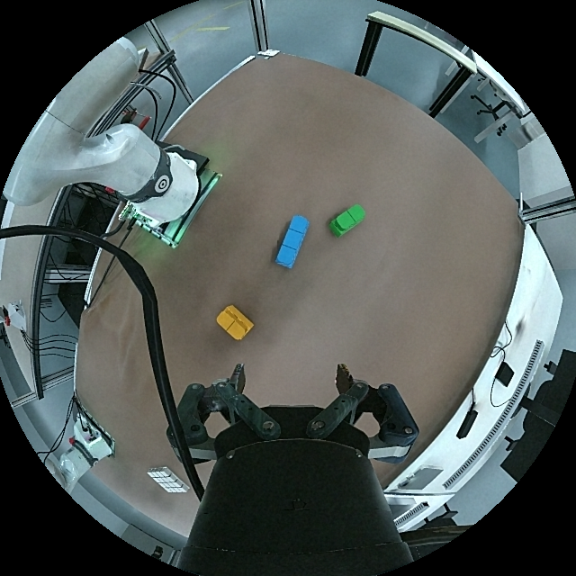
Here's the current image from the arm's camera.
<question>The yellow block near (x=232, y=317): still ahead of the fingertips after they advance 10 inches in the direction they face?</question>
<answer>Nope.</answer>
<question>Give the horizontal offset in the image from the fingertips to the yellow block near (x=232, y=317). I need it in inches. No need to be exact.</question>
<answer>Left 4 inches.</answer>
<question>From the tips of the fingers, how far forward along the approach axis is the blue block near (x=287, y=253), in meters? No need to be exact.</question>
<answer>0.18 meters.</answer>
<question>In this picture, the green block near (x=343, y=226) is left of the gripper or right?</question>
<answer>Right.</answer>
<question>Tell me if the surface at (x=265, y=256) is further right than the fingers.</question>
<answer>Nope.</answer>
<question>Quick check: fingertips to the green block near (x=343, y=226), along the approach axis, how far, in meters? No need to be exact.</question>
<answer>0.18 meters.</answer>
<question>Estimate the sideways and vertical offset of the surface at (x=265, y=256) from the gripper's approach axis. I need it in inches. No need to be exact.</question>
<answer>Left 2 inches / up 5 inches.</answer>
